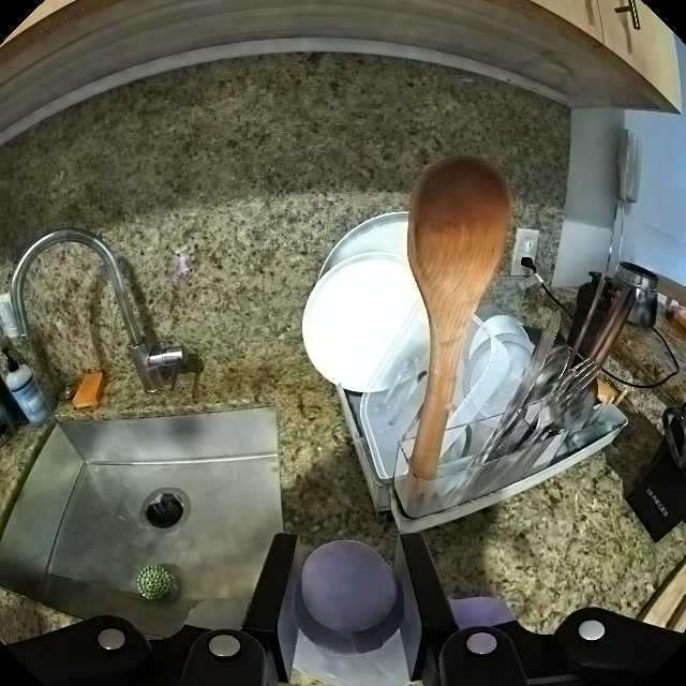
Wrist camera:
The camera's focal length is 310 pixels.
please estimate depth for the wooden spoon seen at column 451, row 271 7.2 in
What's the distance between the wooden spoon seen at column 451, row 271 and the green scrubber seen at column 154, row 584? 22.5 in
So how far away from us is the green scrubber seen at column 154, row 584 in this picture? 12.6 in
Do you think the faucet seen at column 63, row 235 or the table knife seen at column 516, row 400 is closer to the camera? the table knife
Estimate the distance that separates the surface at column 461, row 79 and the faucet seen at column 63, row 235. 28.8 in
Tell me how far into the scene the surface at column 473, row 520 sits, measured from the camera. 12.7 in
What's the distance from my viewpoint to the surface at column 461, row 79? 16.0 in
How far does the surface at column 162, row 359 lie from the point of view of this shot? 20.5 in
